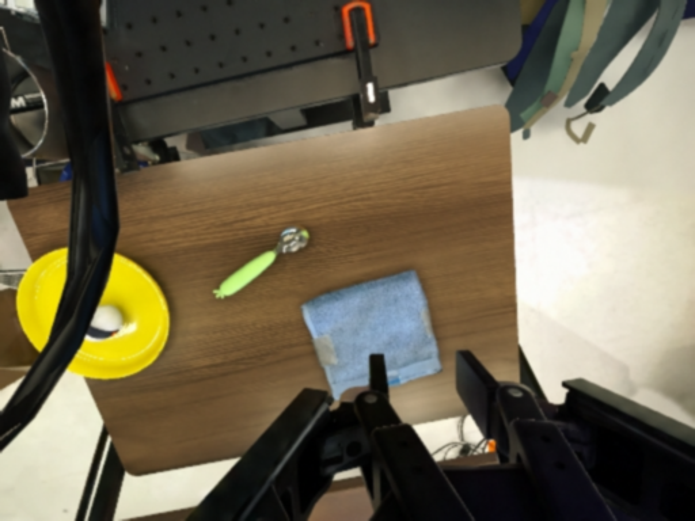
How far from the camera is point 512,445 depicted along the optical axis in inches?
3.78

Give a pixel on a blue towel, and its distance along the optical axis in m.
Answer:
(402, 329), 0.464 m

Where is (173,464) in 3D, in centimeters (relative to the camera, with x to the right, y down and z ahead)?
(-27.2, 31.9, 51.1)

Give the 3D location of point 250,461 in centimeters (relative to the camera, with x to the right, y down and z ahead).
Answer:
(-2.5, 5.1, 8.3)

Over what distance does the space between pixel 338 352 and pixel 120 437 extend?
35.8 centimetres

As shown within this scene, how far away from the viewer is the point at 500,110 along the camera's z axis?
0.404m

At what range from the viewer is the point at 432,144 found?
40.9 centimetres

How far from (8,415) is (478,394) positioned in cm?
13.9

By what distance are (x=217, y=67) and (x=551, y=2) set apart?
2.304 ft

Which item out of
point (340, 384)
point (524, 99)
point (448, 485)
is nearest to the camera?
point (448, 485)

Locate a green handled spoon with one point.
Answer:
(291, 238)

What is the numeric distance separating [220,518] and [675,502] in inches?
4.67

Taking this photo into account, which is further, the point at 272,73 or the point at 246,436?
the point at 246,436

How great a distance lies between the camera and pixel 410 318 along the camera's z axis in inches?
18.10

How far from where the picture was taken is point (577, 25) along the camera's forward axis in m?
0.633

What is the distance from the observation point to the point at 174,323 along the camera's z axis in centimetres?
45.1

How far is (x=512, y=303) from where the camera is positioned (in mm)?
472

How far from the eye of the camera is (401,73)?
1.171ft

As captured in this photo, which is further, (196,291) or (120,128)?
(196,291)
